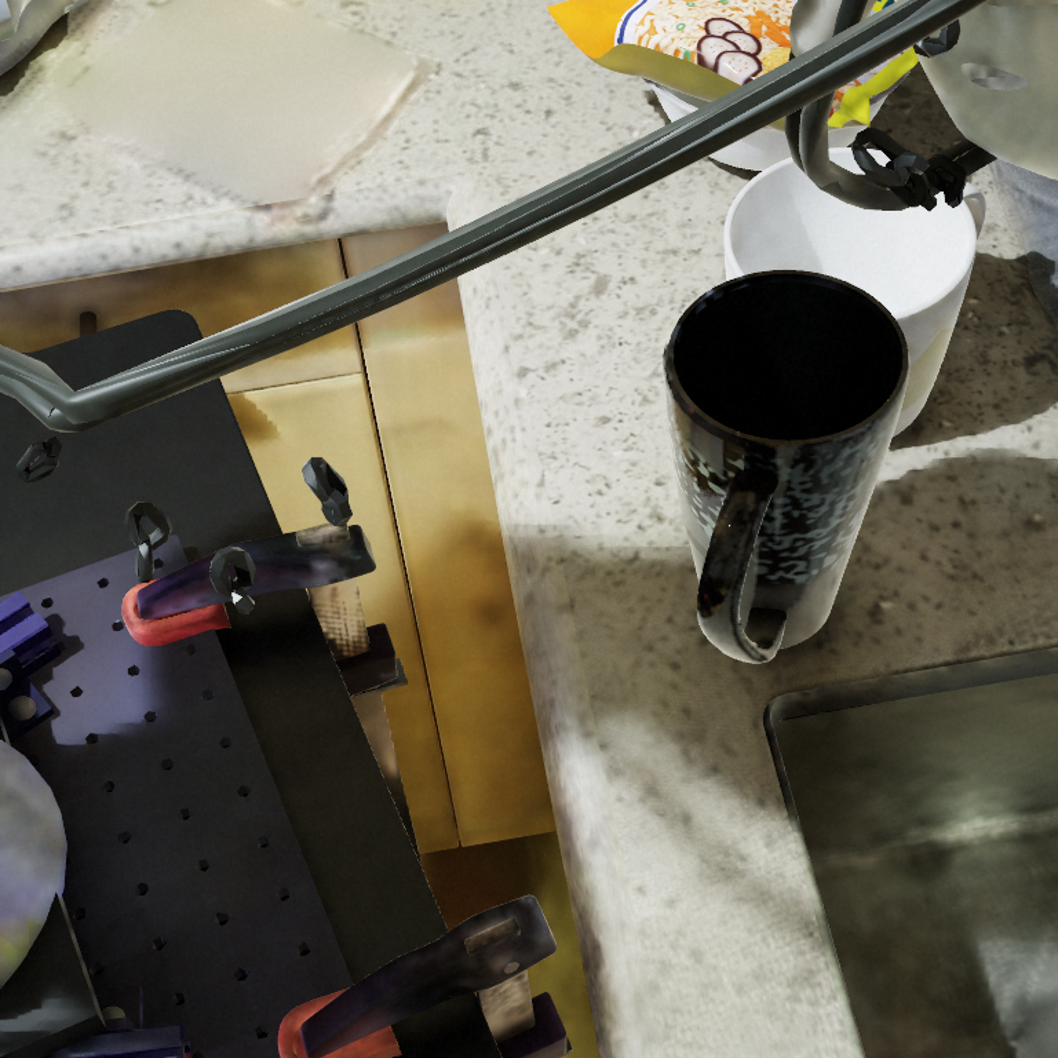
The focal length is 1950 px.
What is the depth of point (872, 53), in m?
0.275
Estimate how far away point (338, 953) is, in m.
0.749
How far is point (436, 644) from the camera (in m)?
1.380
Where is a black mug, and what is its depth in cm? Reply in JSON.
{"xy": [779, 451], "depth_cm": 68.4}
